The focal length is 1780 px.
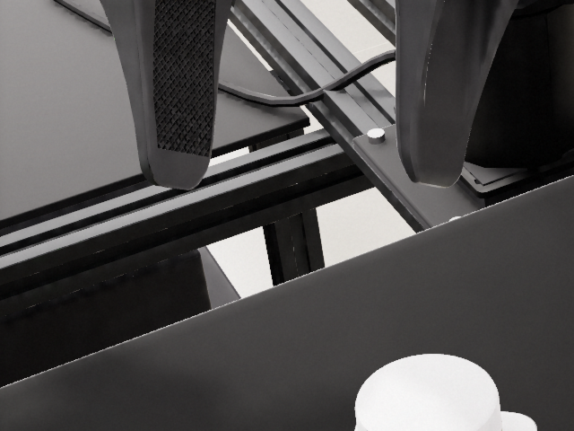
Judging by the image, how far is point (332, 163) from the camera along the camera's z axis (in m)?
0.985

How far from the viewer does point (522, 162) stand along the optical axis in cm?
84.7

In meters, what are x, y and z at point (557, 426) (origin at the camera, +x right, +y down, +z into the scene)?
(0.101, 0.079, 0.667)

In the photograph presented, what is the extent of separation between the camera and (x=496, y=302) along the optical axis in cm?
73.4

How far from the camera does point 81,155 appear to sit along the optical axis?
3.305ft

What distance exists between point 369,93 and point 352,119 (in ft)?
0.089

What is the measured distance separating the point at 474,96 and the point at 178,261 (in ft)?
2.451

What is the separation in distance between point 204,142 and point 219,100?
21.88 inches

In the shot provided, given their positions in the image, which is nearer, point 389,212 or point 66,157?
point 66,157

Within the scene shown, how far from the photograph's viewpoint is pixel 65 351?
3.846 ft

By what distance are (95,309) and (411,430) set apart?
2.270 feet

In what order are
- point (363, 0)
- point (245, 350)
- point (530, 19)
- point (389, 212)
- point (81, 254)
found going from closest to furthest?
point (245, 350) < point (530, 19) < point (81, 254) < point (363, 0) < point (389, 212)

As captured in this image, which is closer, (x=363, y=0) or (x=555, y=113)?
(x=555, y=113)

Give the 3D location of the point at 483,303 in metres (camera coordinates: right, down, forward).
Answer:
(0.081, 0.036, 0.734)

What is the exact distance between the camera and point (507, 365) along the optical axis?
700mm

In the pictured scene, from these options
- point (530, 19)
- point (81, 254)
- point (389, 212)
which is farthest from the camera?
point (389, 212)

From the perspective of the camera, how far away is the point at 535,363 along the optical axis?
2.292 feet

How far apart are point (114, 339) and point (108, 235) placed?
0.242m

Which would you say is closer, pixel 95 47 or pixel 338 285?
pixel 338 285

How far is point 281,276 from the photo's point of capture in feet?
3.885

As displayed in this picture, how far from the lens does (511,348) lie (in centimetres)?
70.8

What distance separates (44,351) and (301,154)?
0.268m

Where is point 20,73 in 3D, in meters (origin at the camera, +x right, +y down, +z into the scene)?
(-0.164, -0.088, 1.097)
